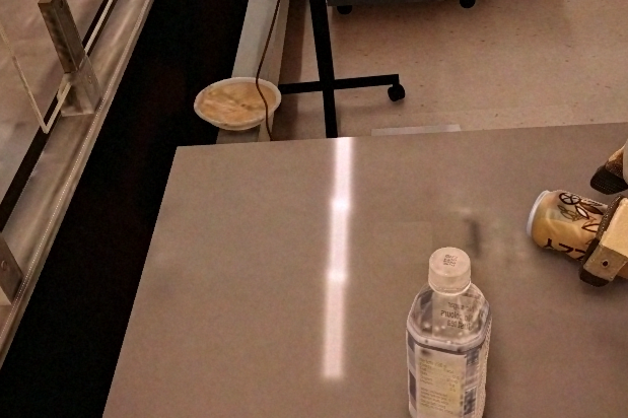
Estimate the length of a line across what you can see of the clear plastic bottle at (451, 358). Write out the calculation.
Real size ≈ 6.3 cm
Edges: (406, 355), (486, 362)
Size in the image = √((486 − 406)² + (362 − 355)²) = 80 px
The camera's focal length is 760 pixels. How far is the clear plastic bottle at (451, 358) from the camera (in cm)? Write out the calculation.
Distance = focal length × real size ÷ size in the image = 760 × 6.3 ÷ 80 = 59.9 cm
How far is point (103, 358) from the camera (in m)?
1.202
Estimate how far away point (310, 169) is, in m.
0.947
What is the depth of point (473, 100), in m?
2.512
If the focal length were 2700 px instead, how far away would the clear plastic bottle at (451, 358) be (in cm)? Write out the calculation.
Distance = focal length × real size ÷ size in the image = 2700 × 6.3 ÷ 80 = 212.6 cm
